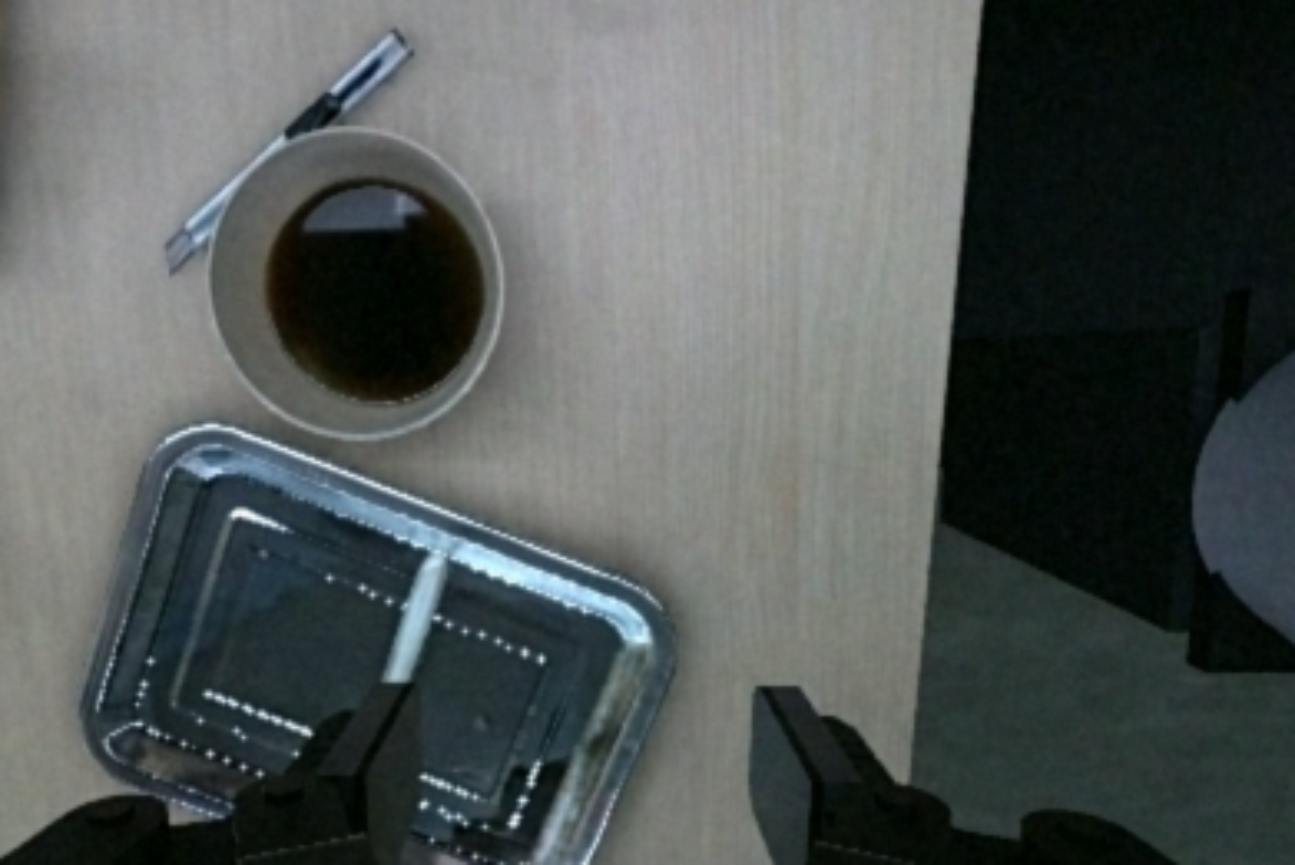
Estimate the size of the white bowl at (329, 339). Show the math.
Actual size ≈ 12.1 cm
Edges: (354, 125), (354, 440)
Size in pixels = 440 - 125 = 315 px
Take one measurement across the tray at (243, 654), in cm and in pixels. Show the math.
Actual size ≈ 26.4 cm
Edges: (111, 576), (628, 778)
Size in pixels = √((628 - 111)² + (778 - 576)²) = 555 px
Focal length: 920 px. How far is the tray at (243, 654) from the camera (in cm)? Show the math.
Distance from the camera = focal length × actual size / size in pixels = 920 × 26.4 / 555 = 43.8 cm
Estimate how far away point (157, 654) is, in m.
0.456
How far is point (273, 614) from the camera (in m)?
0.449
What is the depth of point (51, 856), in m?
0.096
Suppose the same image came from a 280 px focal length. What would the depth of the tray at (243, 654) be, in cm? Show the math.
Distance from the camera = focal length × actual size / size in pixels = 280 × 26.4 / 555 = 13.3 cm
